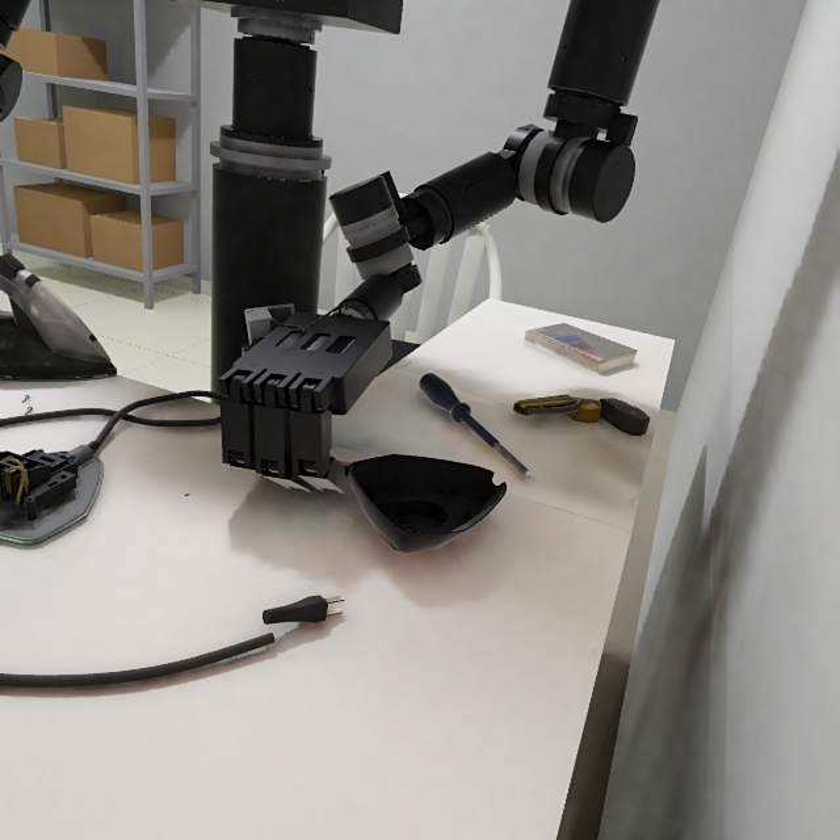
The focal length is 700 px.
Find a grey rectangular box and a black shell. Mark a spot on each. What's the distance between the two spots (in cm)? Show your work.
Grey rectangular box: pixel (553, 339), depth ≈ 116.3 cm
Black shell: pixel (436, 502), depth ≈ 65.8 cm
Offset in the image plane ≈ 29.4 cm
Depth offset = 116.3 − 65.8 = 50.5 cm
Total distance = √(offset in the image plane² + depth offset²) = √(29.4² + 50.5²) = 58.4 cm
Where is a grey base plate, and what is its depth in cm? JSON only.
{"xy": [47, 482], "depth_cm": 59.7}
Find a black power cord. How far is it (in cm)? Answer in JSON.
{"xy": [163, 670], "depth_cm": 44.9}
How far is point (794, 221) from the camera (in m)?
1.006
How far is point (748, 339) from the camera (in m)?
1.145
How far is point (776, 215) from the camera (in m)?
1.287
